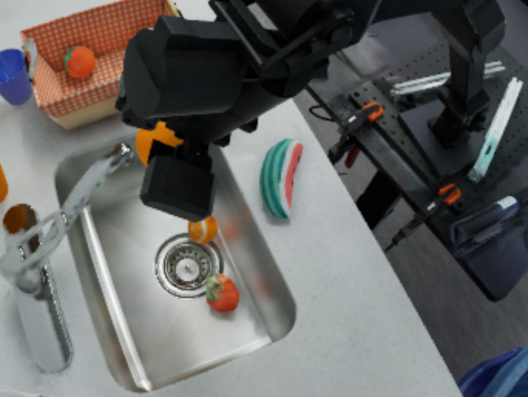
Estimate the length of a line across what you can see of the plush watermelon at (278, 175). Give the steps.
Actual span ≈ 11.7 cm
Edges: (270, 214), (286, 139)
Span in the image = √((286 - 270)² + (214 - 139)²) = 77 px
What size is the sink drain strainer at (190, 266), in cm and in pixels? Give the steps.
Actual span ≈ 8.3 cm
Edges: (163, 266), (211, 266)
Span in the image = 211 - 163 = 48 px
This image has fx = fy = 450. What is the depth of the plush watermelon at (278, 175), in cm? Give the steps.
Distance = focal length · actual span / span in the image = 450 · 11.7 / 77 = 68.4 cm
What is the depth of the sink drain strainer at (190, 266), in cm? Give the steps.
Distance = focal length · actual span / span in the image = 450 · 8.3 / 48 = 77.8 cm
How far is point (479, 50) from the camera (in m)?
0.440
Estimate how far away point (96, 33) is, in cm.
74.9
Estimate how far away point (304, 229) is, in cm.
64.4
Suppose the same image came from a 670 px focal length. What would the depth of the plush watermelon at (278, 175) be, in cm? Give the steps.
Distance = focal length · actual span / span in the image = 670 · 11.7 / 77 = 101.8 cm
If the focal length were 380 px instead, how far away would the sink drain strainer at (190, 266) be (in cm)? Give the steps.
Distance = focal length · actual span / span in the image = 380 · 8.3 / 48 = 65.7 cm
